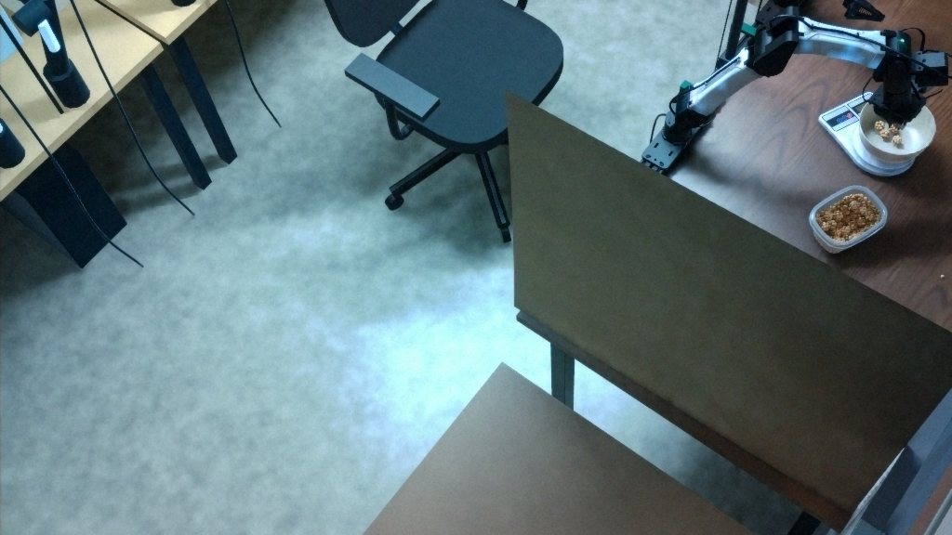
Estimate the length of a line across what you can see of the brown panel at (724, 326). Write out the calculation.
Actual span ≈ 81.7 cm
Endpoints: (512, 210), (916, 432)
Span in pixels = √((916 - 512)² + (432 - 210)²) = 461 px
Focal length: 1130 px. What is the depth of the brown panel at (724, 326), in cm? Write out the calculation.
Depth = focal length × actual span / span in pixels = 1130 × 81.7 / 461 = 200.3 cm
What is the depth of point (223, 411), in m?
3.248
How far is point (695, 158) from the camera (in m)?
2.669
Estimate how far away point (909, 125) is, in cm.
261.7
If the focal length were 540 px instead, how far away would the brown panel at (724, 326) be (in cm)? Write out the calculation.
Depth = focal length × actual span / span in pixels = 540 × 81.7 / 461 = 95.7 cm
